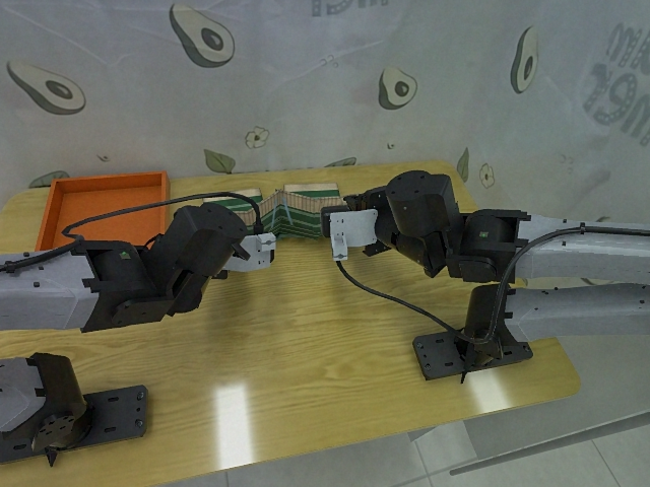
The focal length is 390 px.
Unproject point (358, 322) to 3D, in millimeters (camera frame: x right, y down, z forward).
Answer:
(59, 141, 693)

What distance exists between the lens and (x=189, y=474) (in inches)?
21.05

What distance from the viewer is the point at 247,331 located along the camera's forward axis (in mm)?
663

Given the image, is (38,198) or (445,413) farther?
(38,198)

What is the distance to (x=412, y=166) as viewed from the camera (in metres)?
0.95

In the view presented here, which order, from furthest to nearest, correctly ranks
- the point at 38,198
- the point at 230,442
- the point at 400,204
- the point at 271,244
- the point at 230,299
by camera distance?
the point at 38,198 > the point at 230,299 > the point at 230,442 > the point at 271,244 > the point at 400,204

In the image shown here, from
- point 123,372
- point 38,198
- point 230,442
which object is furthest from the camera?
point 38,198

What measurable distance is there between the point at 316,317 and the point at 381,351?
12.7 cm

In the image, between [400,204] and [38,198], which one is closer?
[400,204]

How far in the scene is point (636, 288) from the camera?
1.448 feet

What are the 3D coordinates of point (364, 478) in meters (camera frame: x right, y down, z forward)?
(0.121, 0.726, 1.195)

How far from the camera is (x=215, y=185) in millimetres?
850

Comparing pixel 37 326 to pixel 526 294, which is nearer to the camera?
pixel 37 326

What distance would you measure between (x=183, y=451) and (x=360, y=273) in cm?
41.3

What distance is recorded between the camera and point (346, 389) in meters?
0.62

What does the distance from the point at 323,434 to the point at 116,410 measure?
0.30 metres

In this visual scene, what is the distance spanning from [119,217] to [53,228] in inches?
4.44

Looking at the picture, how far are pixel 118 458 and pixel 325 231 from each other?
0.43 metres

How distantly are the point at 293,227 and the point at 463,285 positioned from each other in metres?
0.35

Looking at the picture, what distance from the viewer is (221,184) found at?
0.85m

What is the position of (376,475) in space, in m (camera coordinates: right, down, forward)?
(0.160, 0.722, 1.203)

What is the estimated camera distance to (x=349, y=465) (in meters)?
1.21

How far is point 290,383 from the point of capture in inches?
24.39
